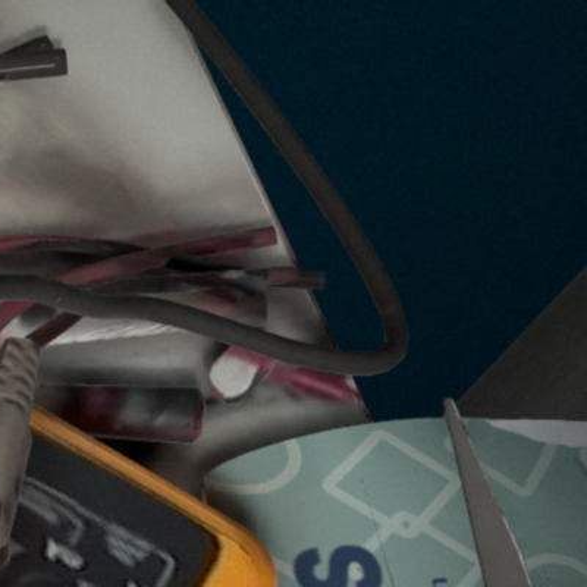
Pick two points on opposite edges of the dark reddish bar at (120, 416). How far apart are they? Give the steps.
Actual size ≈ 1.1 cm
Endpoints: (120, 438), (121, 384)
Size in the image = √((121 - 120)² + (438 - 384)²) = 54 px
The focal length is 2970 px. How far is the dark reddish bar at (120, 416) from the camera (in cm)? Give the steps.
Distance from the camera = focal length · actual size / size in the image = 2970 · 1.1 / 54 = 60.5 cm
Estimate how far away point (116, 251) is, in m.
0.644
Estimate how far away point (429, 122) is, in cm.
153.9
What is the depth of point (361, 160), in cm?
153.0
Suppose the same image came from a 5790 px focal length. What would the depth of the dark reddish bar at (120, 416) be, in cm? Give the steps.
Distance from the camera = focal length · actual size / size in the image = 5790 · 1.1 / 54 = 117.9 cm
